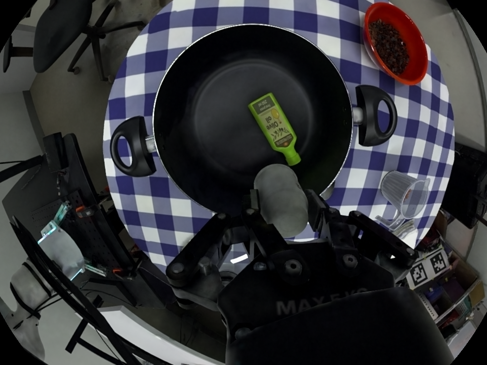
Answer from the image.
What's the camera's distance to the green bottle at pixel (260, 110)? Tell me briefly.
About 26.6 cm from the camera.

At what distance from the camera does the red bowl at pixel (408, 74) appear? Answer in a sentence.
The camera is 22.4 cm from the red bowl at pixel (408, 74).

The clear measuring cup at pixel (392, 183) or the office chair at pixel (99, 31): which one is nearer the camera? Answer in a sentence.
The nearer one is the clear measuring cup.

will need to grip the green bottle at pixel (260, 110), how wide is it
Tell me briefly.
Maybe 4.3 cm.

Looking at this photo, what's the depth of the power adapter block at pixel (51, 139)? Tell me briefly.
Maybe 28.0 cm.

